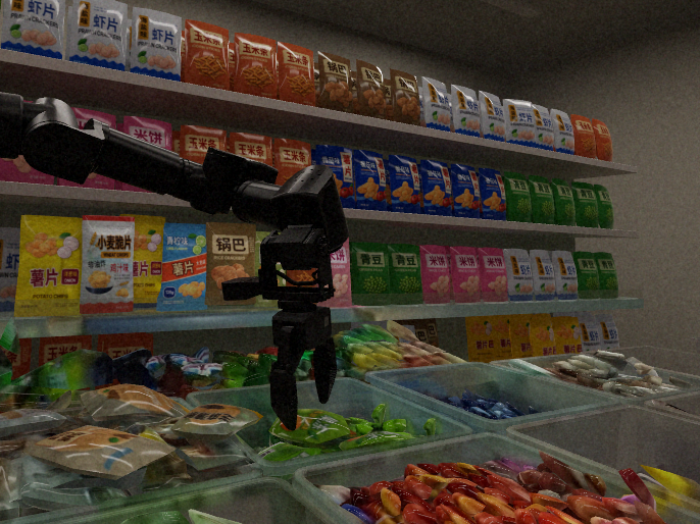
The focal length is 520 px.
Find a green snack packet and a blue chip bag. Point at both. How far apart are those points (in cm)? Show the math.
Green snack packet: pixel (318, 429), depth ≈ 71.9 cm
Blue chip bag: pixel (191, 267), depth ≈ 159.6 cm
Gap in the image plane ≈ 33.5 cm
Depth gap = 159.6 - 71.9 = 87.7 cm
Straight-line distance = √(gap in the image plane² + depth gap²) = √(33.5² + 87.7²) = 93.9 cm
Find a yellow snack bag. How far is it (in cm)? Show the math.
Position in the image: (48, 254)
Edges: (47, 299), (52, 216)
Apparent size = √((52 - 47)² + (299 - 216)²) = 83 px
True size ≈ 22.9 cm
Distance = focal length × true size / apparent size = 520 × 22.9 / 83 = 143.5 cm
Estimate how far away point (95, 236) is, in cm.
146.2
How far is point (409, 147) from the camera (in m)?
2.323
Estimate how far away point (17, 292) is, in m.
1.381
